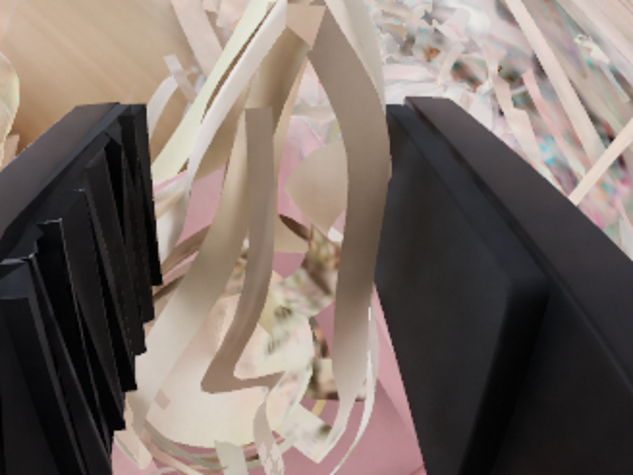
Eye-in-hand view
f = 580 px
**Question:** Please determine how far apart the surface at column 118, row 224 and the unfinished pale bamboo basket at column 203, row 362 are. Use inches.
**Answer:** 3.7 inches

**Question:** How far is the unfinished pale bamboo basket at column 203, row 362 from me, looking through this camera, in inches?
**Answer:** 5.8 inches

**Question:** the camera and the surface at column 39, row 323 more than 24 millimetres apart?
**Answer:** yep

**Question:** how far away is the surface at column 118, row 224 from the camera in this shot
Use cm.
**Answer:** 6.1 centimetres

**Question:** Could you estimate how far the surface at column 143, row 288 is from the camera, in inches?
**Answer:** 2.9 inches

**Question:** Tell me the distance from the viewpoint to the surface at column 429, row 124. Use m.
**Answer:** 0.066 metres

